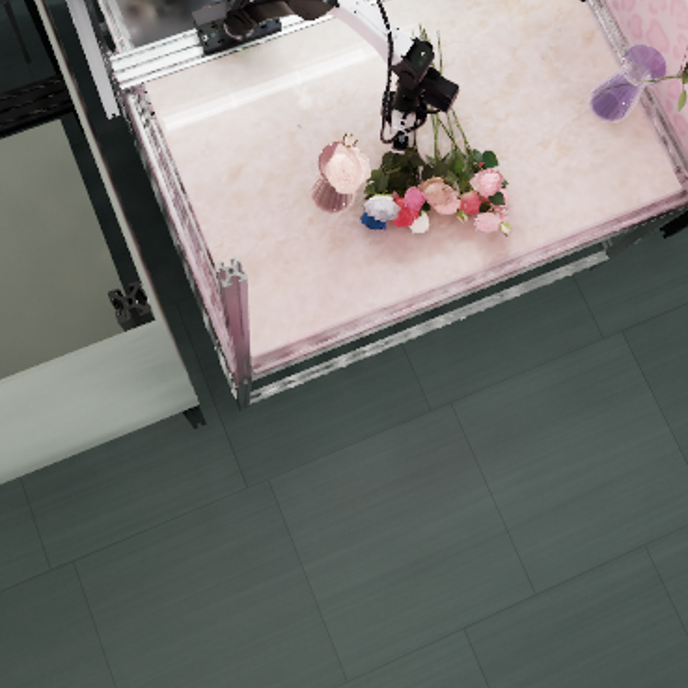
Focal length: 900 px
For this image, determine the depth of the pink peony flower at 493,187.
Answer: ~6.5ft.
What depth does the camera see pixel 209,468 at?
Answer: ~8.8ft.
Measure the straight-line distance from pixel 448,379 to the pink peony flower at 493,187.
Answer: ~3.1ft.
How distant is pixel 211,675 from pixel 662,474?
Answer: ~4.8ft.
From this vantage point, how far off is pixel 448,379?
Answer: ~9.2ft.
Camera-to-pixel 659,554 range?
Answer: ~9.2ft.
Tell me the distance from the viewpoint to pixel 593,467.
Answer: ~9.3ft.
